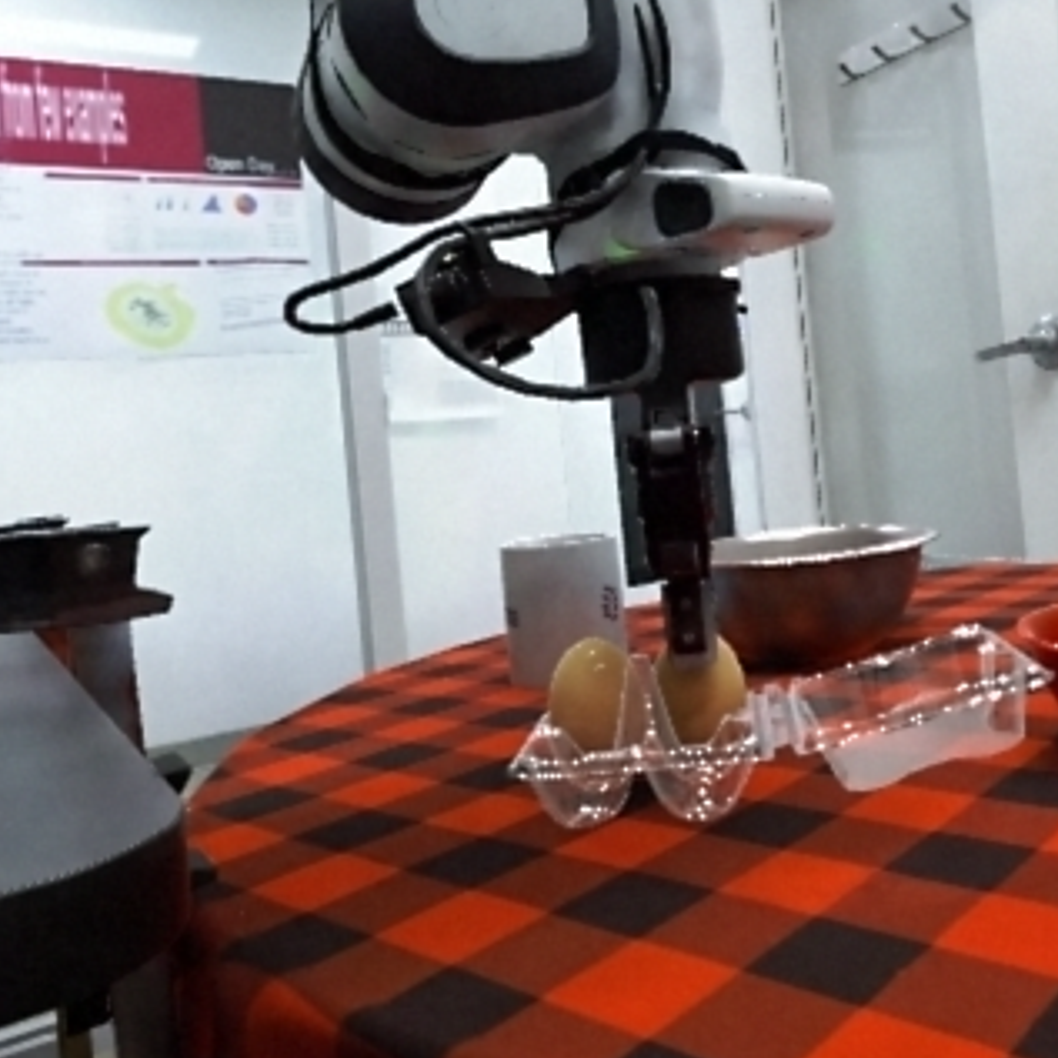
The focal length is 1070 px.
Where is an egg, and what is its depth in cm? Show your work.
Position in the image: (585, 695)
Edges: (578, 747), (594, 637)
Size in pixels = sqrt((594 - 578)^2 + (747 - 637)^2) = 111 px
Real size: about 4.9 cm
Distance = focal length * real size / size in pixels = 1070 * 4.9 / 111 = 47.2 cm
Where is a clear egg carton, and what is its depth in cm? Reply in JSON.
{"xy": [869, 749], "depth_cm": 42.3}
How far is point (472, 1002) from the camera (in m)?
0.309
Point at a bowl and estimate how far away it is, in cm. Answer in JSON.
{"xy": [772, 575], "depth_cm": 68.0}
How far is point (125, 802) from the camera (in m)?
0.191
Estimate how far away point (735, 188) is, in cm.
41.5
